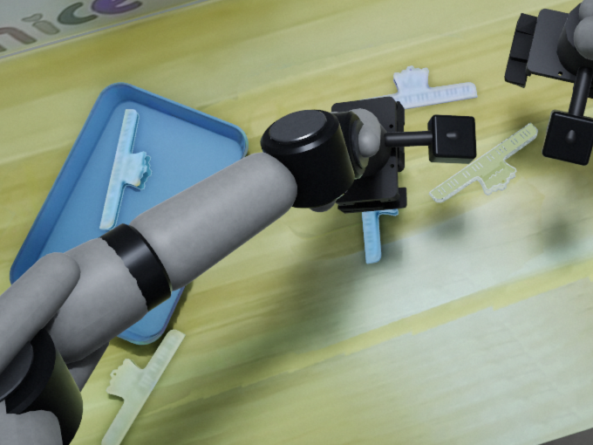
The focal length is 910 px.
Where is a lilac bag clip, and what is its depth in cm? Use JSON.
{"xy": [409, 92], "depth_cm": 106.5}
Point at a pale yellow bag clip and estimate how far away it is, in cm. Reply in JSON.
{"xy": [130, 377], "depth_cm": 98.6}
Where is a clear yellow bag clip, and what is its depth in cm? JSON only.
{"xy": [489, 171], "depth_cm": 103.5}
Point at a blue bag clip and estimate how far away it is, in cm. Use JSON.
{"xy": [372, 224], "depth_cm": 102.7}
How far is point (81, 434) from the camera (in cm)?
98.5
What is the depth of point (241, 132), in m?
1.033
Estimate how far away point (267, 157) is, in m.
0.691
